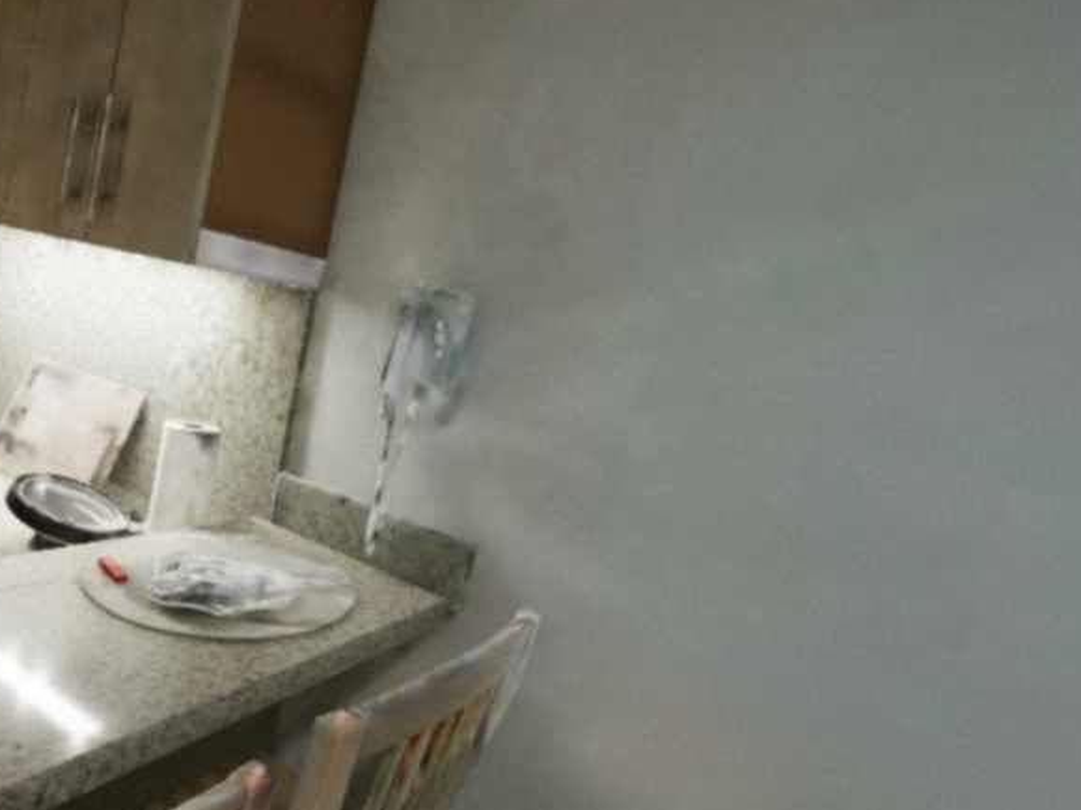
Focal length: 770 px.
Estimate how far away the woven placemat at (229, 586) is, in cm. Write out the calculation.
Real span ≈ 41.5 cm
Edges: (78, 579), (355, 592)
Span in the image = √((355 - 78)² + (592 - 579)²) = 277 px
Distance = focal length × real span / span in the image = 770 × 41.5 / 277 = 115.4 cm
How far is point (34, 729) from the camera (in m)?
0.753
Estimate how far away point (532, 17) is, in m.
1.304
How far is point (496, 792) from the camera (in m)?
1.280
